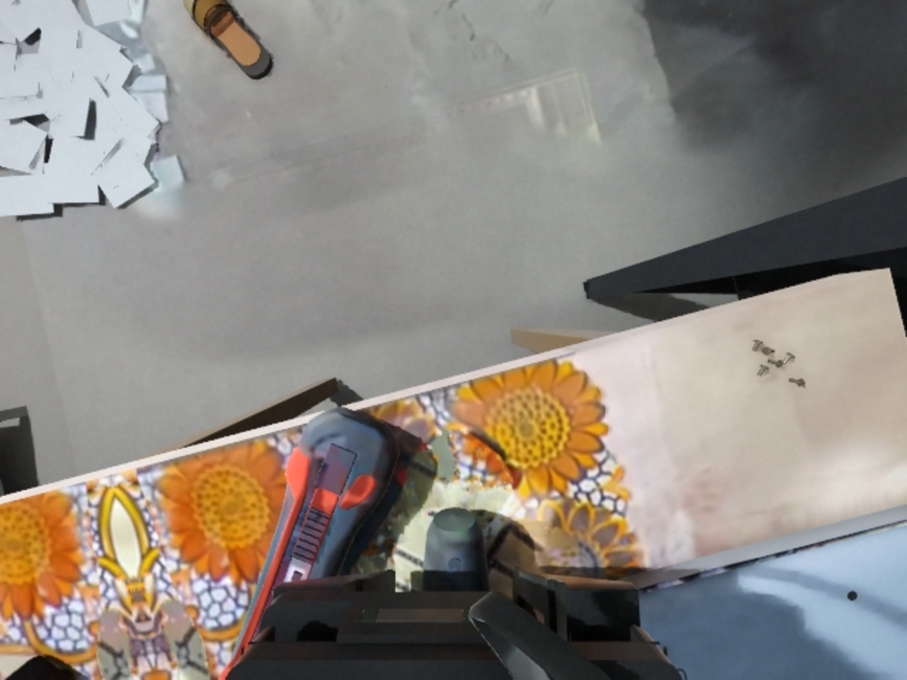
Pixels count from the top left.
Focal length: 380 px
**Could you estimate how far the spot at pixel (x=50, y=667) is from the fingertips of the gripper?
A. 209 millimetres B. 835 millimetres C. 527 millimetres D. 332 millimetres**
A

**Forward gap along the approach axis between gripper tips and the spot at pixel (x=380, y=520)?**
7 millimetres

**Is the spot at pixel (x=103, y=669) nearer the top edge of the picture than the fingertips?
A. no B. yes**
A

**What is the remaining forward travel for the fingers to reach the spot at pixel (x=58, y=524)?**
9 millimetres

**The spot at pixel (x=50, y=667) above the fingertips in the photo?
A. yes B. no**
B

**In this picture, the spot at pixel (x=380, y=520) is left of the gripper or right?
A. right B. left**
B

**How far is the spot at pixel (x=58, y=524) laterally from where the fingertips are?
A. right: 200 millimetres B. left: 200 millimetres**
B

